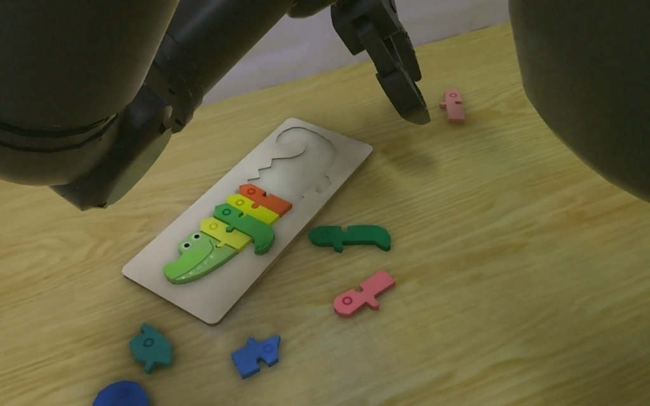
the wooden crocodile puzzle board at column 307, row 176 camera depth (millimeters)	703
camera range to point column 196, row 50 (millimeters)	384
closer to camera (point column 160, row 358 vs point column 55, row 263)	point column 160, row 358
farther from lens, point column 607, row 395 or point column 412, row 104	point column 412, row 104
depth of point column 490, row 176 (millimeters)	690
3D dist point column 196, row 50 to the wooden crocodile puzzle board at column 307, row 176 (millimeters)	331
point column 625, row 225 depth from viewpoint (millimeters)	628
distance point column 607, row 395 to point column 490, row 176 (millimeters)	273
